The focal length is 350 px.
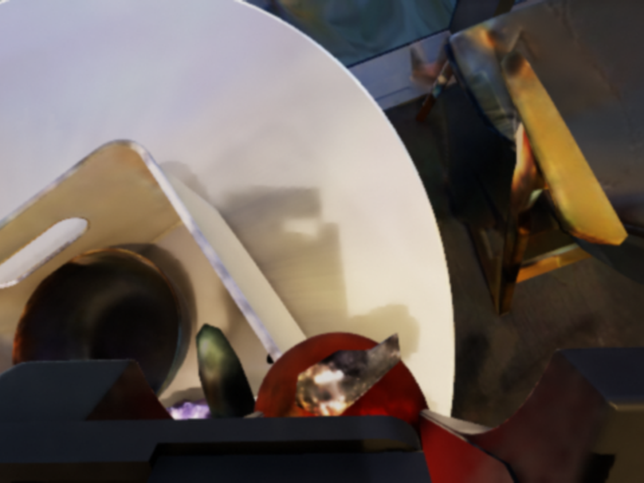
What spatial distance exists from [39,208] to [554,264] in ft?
3.521

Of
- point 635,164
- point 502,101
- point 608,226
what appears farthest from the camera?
point 502,101

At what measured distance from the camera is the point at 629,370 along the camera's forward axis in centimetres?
4.6

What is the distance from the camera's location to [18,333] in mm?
338

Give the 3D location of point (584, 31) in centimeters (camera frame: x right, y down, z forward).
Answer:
(60.5, -48.4, 80.7)

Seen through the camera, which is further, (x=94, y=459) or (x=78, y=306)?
(x=78, y=306)

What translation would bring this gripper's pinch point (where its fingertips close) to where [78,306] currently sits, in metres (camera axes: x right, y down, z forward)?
(-0.279, -0.001, 0.238)

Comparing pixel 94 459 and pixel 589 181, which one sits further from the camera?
pixel 589 181

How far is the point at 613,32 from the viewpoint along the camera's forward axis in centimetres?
80.3

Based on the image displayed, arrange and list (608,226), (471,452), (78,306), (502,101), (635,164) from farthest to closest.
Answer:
(502,101) → (635,164) → (608,226) → (78,306) → (471,452)

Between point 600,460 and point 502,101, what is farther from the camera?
point 502,101

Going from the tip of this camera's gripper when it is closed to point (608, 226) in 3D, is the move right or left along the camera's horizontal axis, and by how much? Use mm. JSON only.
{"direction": "right", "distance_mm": 440}

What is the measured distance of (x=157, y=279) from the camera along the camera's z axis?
39.3cm

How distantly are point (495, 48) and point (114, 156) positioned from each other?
85.7 cm

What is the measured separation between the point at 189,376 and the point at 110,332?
10.7 cm

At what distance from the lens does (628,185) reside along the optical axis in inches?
26.40

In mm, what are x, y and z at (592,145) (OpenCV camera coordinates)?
(565, -200, 730)

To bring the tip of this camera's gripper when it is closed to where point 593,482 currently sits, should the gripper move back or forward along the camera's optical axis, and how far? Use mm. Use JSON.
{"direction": "back", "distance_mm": 104}

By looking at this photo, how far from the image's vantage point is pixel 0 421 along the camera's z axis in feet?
0.140

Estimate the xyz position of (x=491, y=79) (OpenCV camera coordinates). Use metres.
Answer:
(0.385, -0.367, 0.794)

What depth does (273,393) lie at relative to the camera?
128 mm

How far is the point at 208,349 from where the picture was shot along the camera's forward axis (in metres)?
0.166

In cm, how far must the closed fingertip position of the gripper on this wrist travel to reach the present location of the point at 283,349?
10.8

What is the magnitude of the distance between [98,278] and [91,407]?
40.8 cm

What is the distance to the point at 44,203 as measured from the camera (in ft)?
0.896

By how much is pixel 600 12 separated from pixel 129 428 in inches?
45.50

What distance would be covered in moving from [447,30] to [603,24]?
0.573 meters
